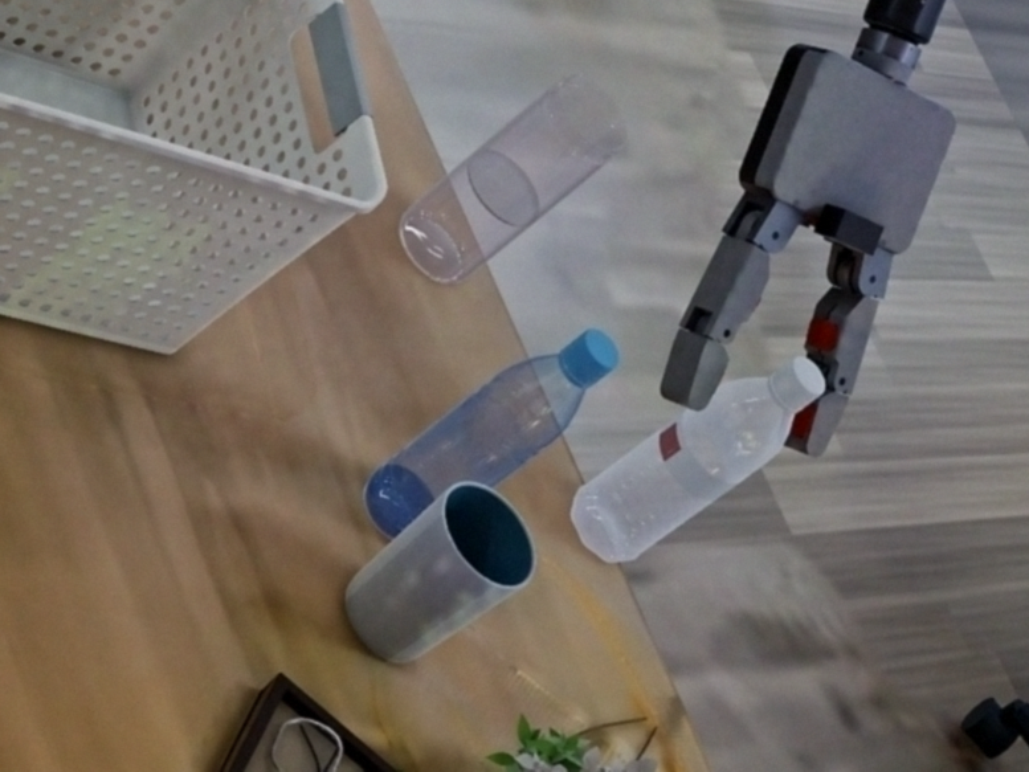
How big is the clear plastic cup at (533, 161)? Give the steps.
Real size ≈ 19.4 cm
Endpoints: (413, 263), (611, 97)
Apparent size = √((611 − 413)² + (263 − 97)²) = 258 px
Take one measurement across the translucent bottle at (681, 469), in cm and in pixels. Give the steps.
Real size ≈ 6.5 cm
Endpoints: (655, 433), (708, 505)
Apparent size = √((708 − 655)² + (505 − 433)²) = 89 px
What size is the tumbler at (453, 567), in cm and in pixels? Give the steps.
Real size ≈ 13.3 cm
Endpoints: (368, 647), (515, 509)
Apparent size = √((515 − 368)² + (647 − 509)²) = 202 px
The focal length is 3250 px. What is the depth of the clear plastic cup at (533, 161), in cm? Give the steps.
Depth = focal length × real size ÷ apparent size = 3250 × 19.4 ÷ 258 = 244.4 cm
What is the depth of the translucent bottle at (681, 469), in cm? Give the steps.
Depth = focal length × real size ÷ apparent size = 3250 × 6.5 ÷ 89 = 237.4 cm
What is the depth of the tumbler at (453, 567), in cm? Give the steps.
Depth = focal length × real size ÷ apparent size = 3250 × 13.3 ÷ 202 = 214.0 cm
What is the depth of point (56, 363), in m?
2.098
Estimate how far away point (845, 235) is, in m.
2.291
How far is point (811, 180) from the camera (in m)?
2.293
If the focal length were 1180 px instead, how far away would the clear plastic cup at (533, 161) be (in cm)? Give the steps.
Depth = focal length × real size ÷ apparent size = 1180 × 19.4 ÷ 258 = 88.7 cm
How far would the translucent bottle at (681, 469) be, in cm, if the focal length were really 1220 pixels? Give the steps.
Depth = focal length × real size ÷ apparent size = 1220 × 6.5 ÷ 89 = 89.1 cm
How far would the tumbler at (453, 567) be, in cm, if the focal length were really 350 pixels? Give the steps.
Depth = focal length × real size ÷ apparent size = 350 × 13.3 ÷ 202 = 23.0 cm
